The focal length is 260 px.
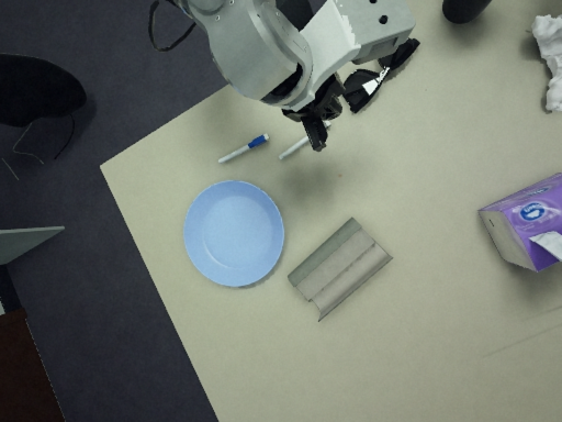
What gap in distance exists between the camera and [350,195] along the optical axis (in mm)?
448

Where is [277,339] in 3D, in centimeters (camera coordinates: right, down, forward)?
(-0.7, 23.3, 47.4)

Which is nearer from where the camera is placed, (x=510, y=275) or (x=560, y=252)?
(x=560, y=252)

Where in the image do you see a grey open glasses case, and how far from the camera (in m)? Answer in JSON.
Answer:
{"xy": [335, 252], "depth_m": 0.427}

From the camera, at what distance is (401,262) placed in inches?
17.05

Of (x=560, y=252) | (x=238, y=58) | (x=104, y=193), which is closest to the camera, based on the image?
(x=238, y=58)

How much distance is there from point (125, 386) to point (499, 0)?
204.3 centimetres

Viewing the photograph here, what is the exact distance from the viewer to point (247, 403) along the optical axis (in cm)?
48.6

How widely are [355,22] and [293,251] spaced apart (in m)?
0.346

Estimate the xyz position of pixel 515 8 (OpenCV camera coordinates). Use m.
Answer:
(0.359, -0.310, 0.399)

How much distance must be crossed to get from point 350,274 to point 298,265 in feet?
0.301

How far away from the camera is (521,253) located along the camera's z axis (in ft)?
1.173

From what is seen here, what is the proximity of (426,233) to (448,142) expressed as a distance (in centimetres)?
15.0

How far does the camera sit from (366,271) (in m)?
0.432

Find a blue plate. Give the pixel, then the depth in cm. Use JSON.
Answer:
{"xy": [215, 244], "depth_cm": 49.2}

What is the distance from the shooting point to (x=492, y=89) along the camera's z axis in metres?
0.406

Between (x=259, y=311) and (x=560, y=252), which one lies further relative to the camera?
(x=259, y=311)

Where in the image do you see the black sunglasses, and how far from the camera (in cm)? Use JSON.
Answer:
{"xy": [364, 81], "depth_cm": 42.8}

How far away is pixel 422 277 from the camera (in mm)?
427

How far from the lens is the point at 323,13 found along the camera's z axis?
0.208m
